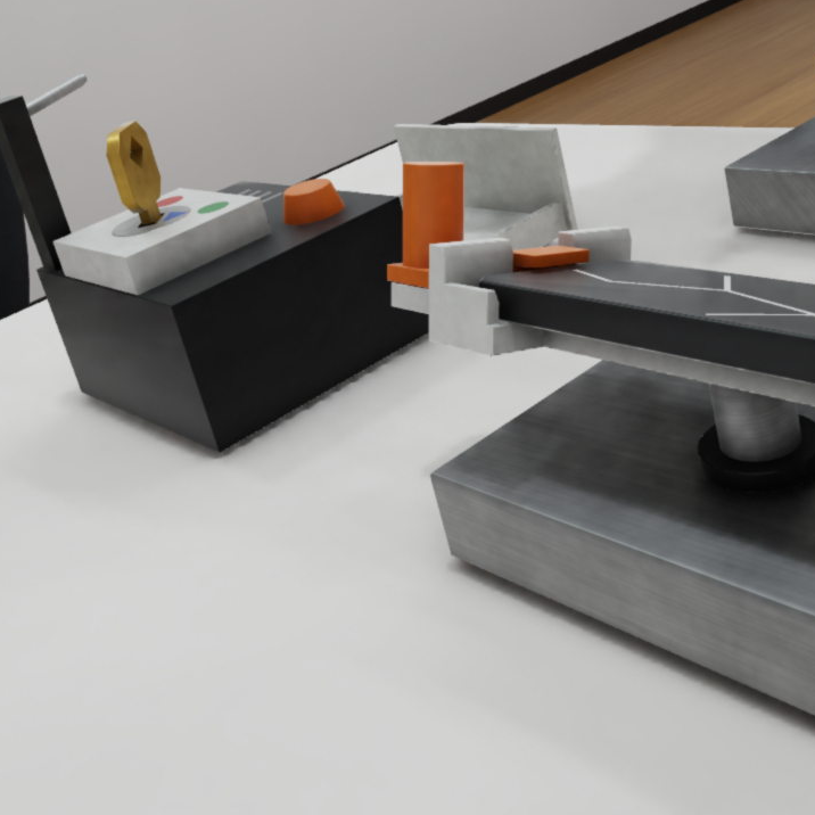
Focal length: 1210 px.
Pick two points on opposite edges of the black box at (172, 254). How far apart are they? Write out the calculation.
Real size ≈ 13.2 cm
Opposite edges: (46, 295), (369, 193)
Size in the image = √((369 - 46)² + (295 - 193)²) = 339 px
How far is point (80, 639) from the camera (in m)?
0.329
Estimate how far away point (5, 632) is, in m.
0.341
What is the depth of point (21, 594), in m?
0.359
